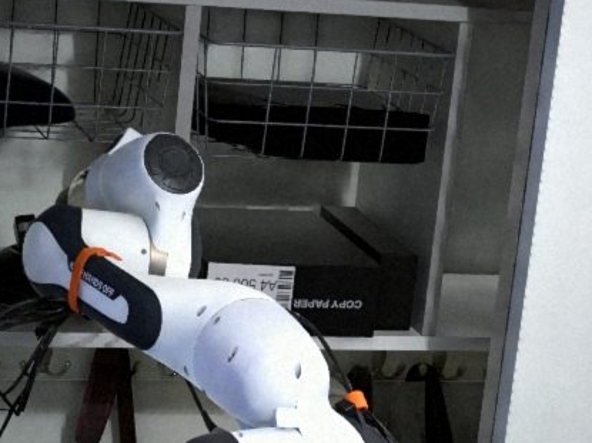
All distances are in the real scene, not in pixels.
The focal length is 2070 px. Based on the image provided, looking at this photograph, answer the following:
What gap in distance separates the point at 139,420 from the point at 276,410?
3.278ft

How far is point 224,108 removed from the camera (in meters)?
2.51

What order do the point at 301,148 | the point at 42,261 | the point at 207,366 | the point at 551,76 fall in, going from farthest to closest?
the point at 301,148 → the point at 551,76 → the point at 42,261 → the point at 207,366

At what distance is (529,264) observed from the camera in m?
2.28

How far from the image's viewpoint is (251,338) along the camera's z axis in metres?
1.89

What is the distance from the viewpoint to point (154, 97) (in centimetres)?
247.6

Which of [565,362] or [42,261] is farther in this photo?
[565,362]

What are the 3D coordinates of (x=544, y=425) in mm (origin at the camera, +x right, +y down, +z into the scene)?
(280, 230, 2335)

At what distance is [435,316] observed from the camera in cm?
259.7

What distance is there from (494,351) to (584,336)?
10.8 cm

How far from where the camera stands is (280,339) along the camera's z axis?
187.9cm

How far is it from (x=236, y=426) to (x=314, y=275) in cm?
43.3

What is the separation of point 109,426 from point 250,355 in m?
0.99

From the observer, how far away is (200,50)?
273.3 cm

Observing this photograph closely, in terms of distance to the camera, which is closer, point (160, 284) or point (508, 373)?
point (160, 284)

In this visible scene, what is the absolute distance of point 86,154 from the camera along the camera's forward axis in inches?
107.23

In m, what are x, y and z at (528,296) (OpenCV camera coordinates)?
(0.257, 0.083, 2.288)
